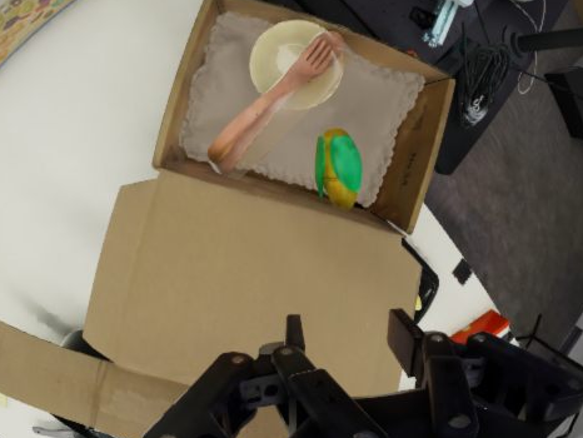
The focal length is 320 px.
Check whether the distance from the camera to the toy corn cob at (338, 175) exceeds 230 mm.

yes

depth of the reddish-brown utensils at (317, 76)

247 mm

Pixel (217, 214) and pixel (437, 260): which of them is farther from the lens?

pixel (437, 260)

What's the range from the camera to pixel (349, 407)?

75 mm

Judging by depth only, is pixel (432, 109) nearer to the viewer than pixel (238, 309)?

no

Estimate the distance that separates the reddish-brown utensils at (317, 76) and the toy corn cob at (338, 175).

94 mm

